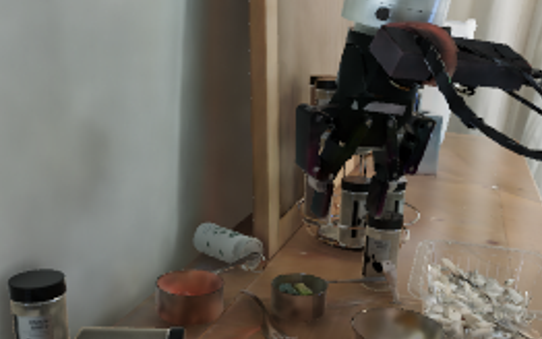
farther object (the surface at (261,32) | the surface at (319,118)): surface at (261,32)
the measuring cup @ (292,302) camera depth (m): 0.66
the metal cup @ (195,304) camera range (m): 0.64
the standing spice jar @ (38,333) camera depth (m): 0.51
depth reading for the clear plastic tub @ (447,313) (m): 0.59
